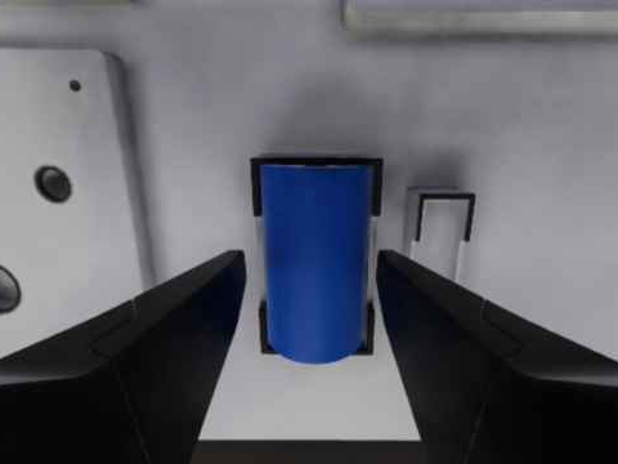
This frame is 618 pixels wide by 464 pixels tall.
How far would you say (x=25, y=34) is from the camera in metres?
0.099

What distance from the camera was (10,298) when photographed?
123mm

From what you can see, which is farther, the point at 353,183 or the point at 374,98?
the point at 374,98

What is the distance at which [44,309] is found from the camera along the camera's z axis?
11.5 centimetres

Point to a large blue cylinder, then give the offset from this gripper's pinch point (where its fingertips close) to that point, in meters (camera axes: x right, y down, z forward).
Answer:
[312,212], offset (0.000, -0.016, -0.013)

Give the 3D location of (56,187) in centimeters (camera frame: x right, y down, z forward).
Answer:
(-8.8, -1.5, 10.8)

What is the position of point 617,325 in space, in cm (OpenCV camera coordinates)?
(12.6, 3.8, 12.1)

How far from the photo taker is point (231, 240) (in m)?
0.115

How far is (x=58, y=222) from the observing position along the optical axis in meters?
0.106

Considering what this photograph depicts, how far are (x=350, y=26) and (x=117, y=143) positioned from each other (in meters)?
0.081

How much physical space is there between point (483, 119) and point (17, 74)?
5.80 inches

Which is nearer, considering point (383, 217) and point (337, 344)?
point (337, 344)

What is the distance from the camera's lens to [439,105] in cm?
10.0

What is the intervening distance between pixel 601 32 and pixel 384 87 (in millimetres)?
69

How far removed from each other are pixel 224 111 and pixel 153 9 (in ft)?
0.117

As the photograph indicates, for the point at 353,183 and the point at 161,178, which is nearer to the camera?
the point at 353,183

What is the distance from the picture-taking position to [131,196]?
0.105 m

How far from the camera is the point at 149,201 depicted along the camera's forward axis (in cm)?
11.2
